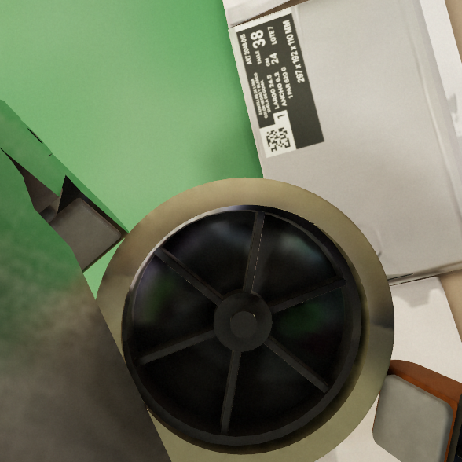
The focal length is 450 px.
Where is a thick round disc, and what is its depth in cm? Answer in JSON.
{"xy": [272, 345], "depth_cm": 14.0}
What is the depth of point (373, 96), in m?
0.290
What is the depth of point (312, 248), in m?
0.151
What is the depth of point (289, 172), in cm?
29.9
